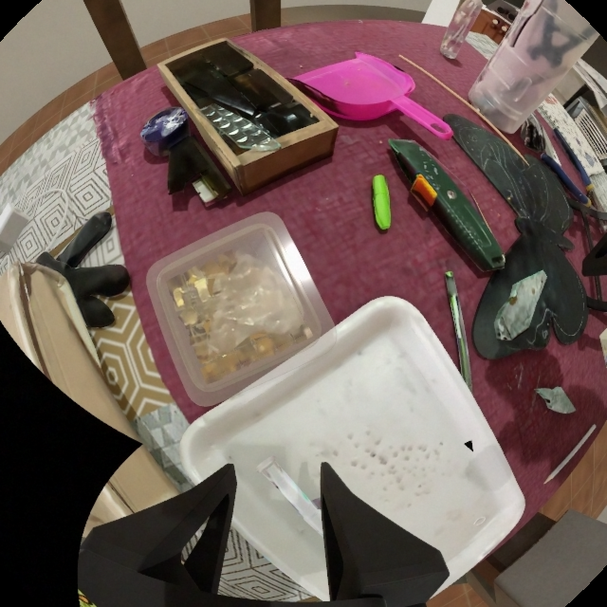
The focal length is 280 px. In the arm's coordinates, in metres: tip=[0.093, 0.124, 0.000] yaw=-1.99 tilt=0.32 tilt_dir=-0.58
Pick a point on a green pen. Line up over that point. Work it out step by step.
Green pen: pixel (381, 187)
Spot straight below the gripper: (281, 426)
Offset right in the picture ≈ 0.082 m
Offset up in the picture ≈ 0.191 m
Picture right, in the arm's axes = (cos(yaw), sin(yaw)) = (cos(-1.99), sin(-1.99)) = (-0.407, -0.913)
Picture up, in the arm's axes = (-sin(yaw), cos(yaw)) = (0.913, -0.407)
Move = offset right × picture right + offset up × picture up = 0.082 × (-0.407, -0.913) + 0.191 × (0.913, -0.407) = (0.141, -0.153) m
Goal = tip + move = (0.093, 0.124) + (0.141, -0.153) = (0.234, -0.029) m
Distance to move = √(0.141² + (-0.153)²) = 0.208 m
Lined up to begin with (within 0.02 m)? 0.208 ≥ 0.02, so no
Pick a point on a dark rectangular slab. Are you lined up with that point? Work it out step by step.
Dark rectangular slab: pixel (263, 93)
Spot straight below the gripper: (281, 426)
Offset right in the picture ≈ -0.023 m
Offset up in the picture ≈ 0.288 m
Picture right, in the arm's axes = (cos(yaw), sin(yaw)) = (cos(-1.99), sin(-1.99)) = (-0.407, -0.913)
Picture up, in the arm's axes = (-sin(yaw), cos(yaw)) = (0.913, -0.407)
Move = offset right × picture right + offset up × picture up = -0.023 × (-0.407, -0.913) + 0.288 × (0.913, -0.407) = (0.272, -0.096) m
Goal = tip + move = (0.093, 0.124) + (0.272, -0.096) = (0.365, 0.028) m
Distance to move = √(0.272² + (-0.096)²) = 0.288 m
Lined up (within 0.02 m)? 0.288 ≥ 0.02, so no
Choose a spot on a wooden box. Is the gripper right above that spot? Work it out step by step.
Wooden box: pixel (257, 174)
Spot straight below the gripper: (281, 426)
Offset right in the picture ≈ -0.021 m
Offset up in the picture ≈ 0.195 m
Picture right, in the arm's axes = (cos(yaw), sin(yaw)) = (cos(-1.99), sin(-1.99)) = (-0.407, -0.913)
Picture up, in the arm's axes = (-sin(yaw), cos(yaw)) = (0.913, -0.407)
Move = offset right × picture right + offset up × picture up = -0.021 × (-0.407, -0.913) + 0.195 × (0.913, -0.407) = (0.187, -0.060) m
Goal = tip + move = (0.093, 0.124) + (0.187, -0.060) = (0.280, 0.064) m
Distance to move = √(0.187² + (-0.060)²) = 0.196 m
Lined up (within 0.02 m)? 0.196 ≥ 0.02, so no
